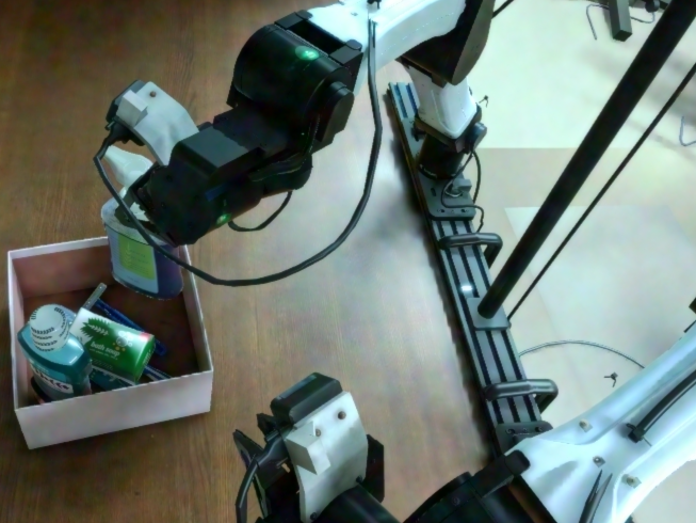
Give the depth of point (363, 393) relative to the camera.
Roughly 0.854 meters.

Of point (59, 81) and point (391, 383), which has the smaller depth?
Point (391, 383).

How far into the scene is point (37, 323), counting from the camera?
Roughly 0.631 meters.

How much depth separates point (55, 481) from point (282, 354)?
Roughly 0.135 meters.

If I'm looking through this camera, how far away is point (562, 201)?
Roughly 0.744 meters.

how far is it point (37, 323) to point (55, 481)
Roughly 0.192 meters.

